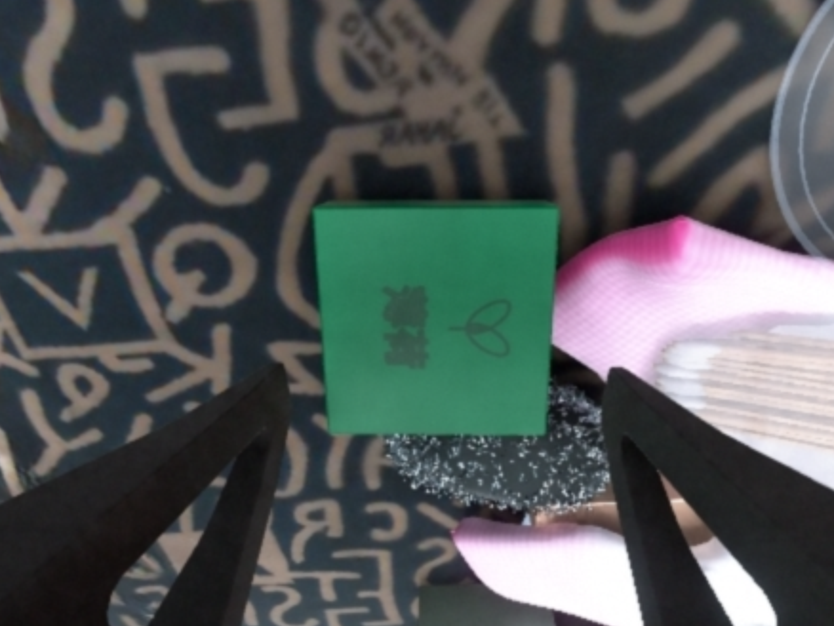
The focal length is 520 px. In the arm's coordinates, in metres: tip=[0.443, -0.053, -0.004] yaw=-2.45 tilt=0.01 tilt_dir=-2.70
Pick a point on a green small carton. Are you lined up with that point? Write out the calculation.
Green small carton: pixel (459, 333)
Where the gripper would land: (445, 344)
Gap right in the picture ≈ 0.004 m
Gap up in the picture ≈ 0.003 m
Picture right, in the arm's axes = (cos(yaw), sin(yaw)) = (cos(-2.45), sin(-2.45)) = (-0.770, -0.638)
Picture up, in the arm's axes = (-sin(yaw), cos(yaw)) = (0.638, -0.770)
Move = gap right × picture right + gap up × picture up = 0.004 × (-0.770, -0.638) + 0.003 × (0.638, -0.770) = (-0.001, -0.005) m
Goal = tip + move = (0.443, -0.053) + (-0.001, -0.005) = (0.442, -0.058) m
Distance to move = √((-0.001)² + (-0.005)²) = 0.005 m
Lined up (within 0.02 m)? 0.005 < 0.02, so yes
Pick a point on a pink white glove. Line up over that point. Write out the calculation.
Pink white glove: pixel (520, 567)
Where the gripper would land: (445, 344)
Gap right in the picture ≈ 0.027 m
Gap up in the picture ≈ -0.099 m
Picture right, in the arm's axes = (cos(yaw), sin(yaw)) = (cos(-2.45), sin(-2.45)) = (-0.770, -0.638)
Picture up, in the arm's axes = (-sin(yaw), cos(yaw)) = (0.638, -0.770)
Move = gap right × picture right + gap up × picture up = 0.027 × (-0.770, -0.638) + (-0.099) × (0.638, -0.770) = (-0.084, 0.059) m
Goal = tip + move = (0.443, -0.053) + (-0.084, 0.059) = (0.359, 0.006) m
Distance to move = √((-0.084)² + 0.059²) = 0.103 m
Lined up before the move (within 0.02 m)? 0.103 ≥ 0.02, so no
